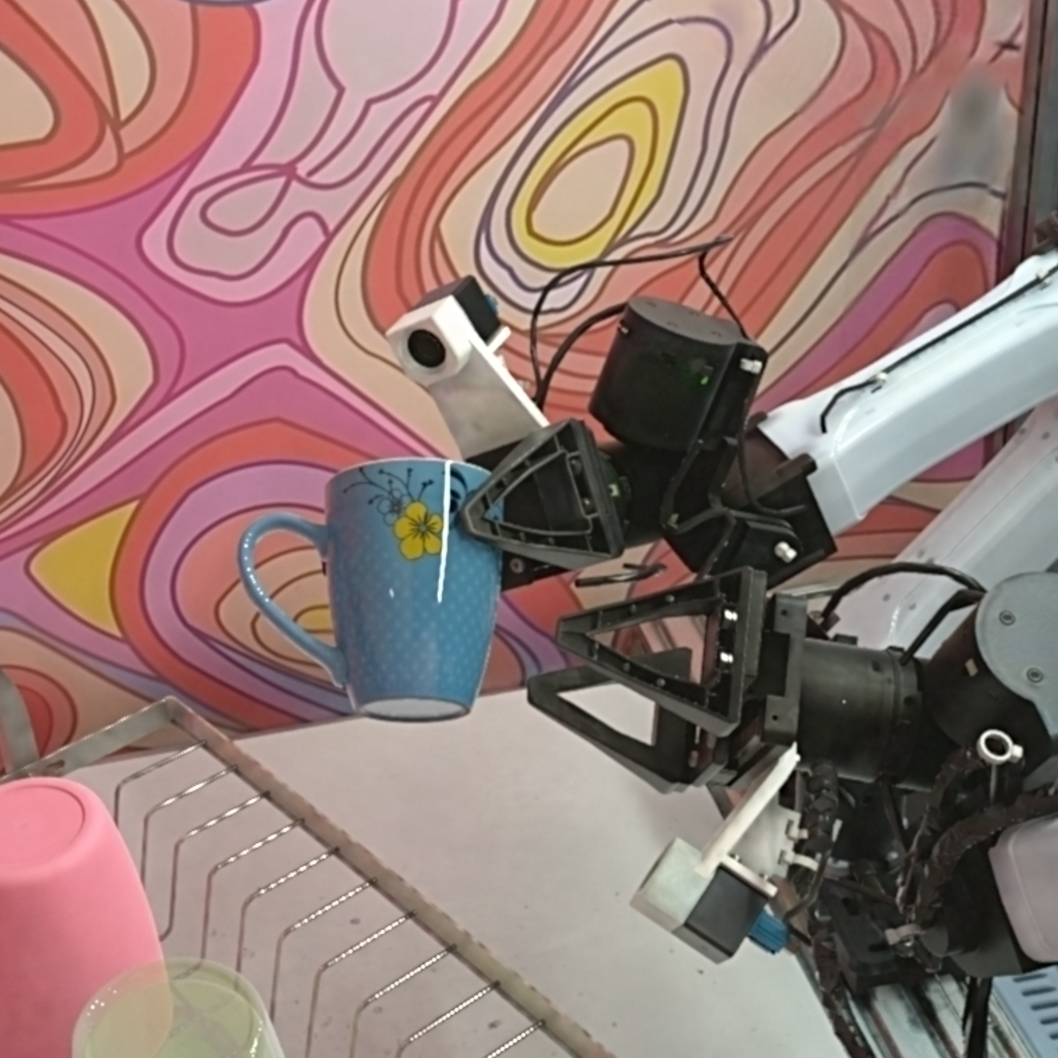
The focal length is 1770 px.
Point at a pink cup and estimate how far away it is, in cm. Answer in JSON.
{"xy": [67, 887], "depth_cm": 61.3}
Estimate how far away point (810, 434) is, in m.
0.910
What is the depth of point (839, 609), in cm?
101.2
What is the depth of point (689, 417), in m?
0.868
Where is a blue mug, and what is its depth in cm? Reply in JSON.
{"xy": [420, 627], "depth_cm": 74.9}
